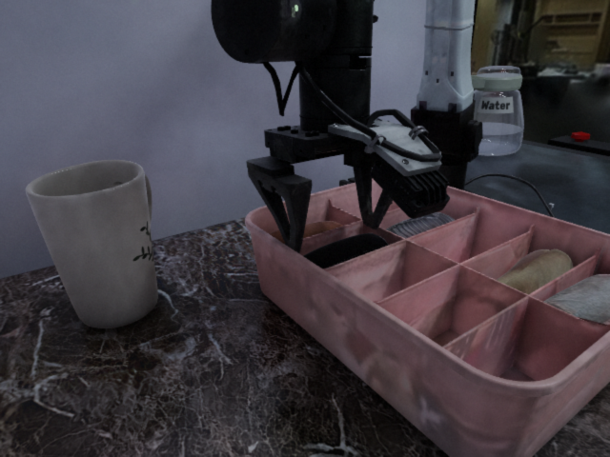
> Distance of the surface at (x=157, y=68) from the lens?
approx. 56.7 cm
> does the beige mug at pixel (x=96, y=267) sit closer to the lens than the surface at (x=383, y=29) does
Yes or no?
yes
> How far does the beige mug at pixel (x=96, y=267) sit from the surface at (x=326, y=393)?
approx. 21.7 cm
> Need the farther of the surface at (x=502, y=366) and the surface at (x=133, y=256) from the camera.
the surface at (x=133, y=256)
> Can you tell if the surface at (x=281, y=330) is closer to the camera than the surface at (x=6, y=65)? Yes or no?
yes
